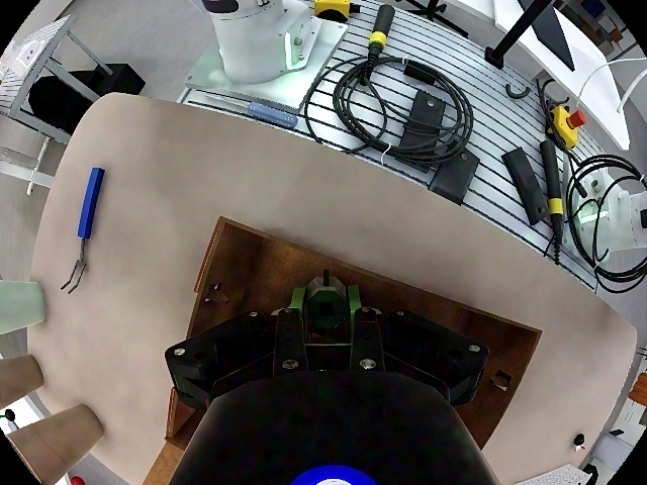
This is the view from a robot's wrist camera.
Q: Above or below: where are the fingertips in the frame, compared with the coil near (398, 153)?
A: Below.
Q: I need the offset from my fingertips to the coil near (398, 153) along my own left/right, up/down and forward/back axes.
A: 114 mm to the right, 154 mm up and 210 mm forward.
